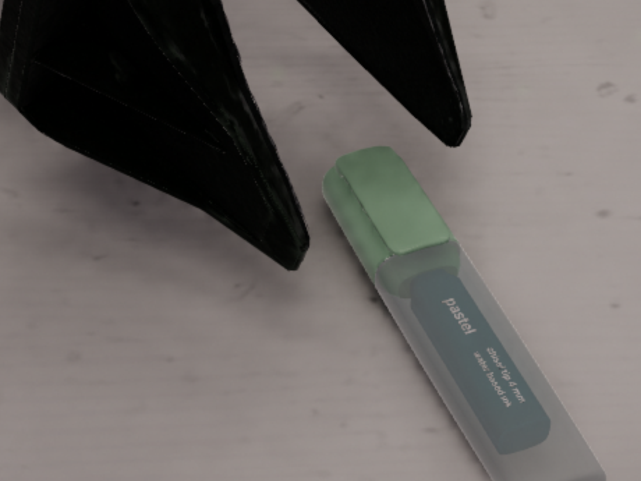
the point at [180, 413] camera depth	16.6 inches
the green capped marker at pixel [488, 384] z-depth	16.1 inches
the point at [485, 271] camera distance	18.1 inches
distance from camera to the point at [284, 186]	15.8 inches
more distant: the point at [631, 71] or the point at [287, 307]	the point at [631, 71]
the point at [492, 226] z-depth	18.6 inches
the point at [230, 442] depth from viewpoint	16.4 inches
